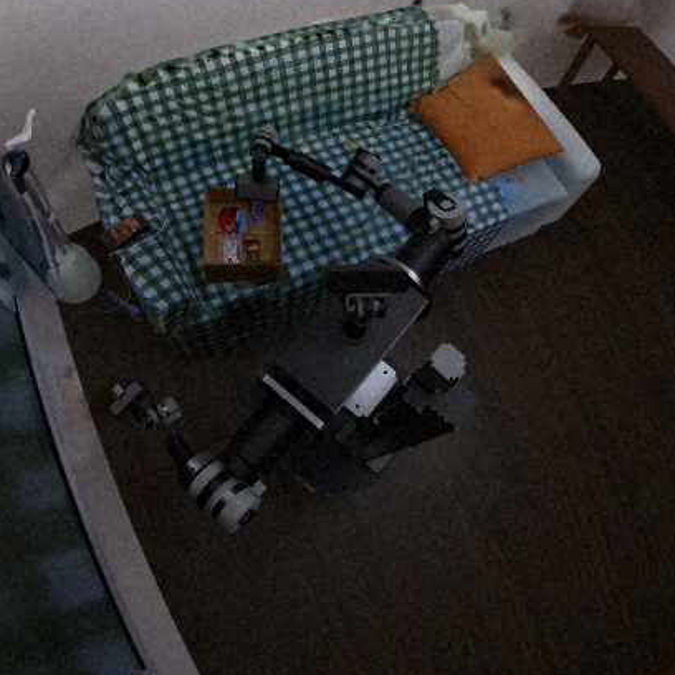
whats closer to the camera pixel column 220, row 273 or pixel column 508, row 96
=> Pixel column 220, row 273
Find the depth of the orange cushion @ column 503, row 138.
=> About 1.84 m
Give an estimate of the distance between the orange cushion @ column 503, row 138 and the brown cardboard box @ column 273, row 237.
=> About 1.05 m
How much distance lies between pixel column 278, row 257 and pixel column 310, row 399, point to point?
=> About 0.81 m
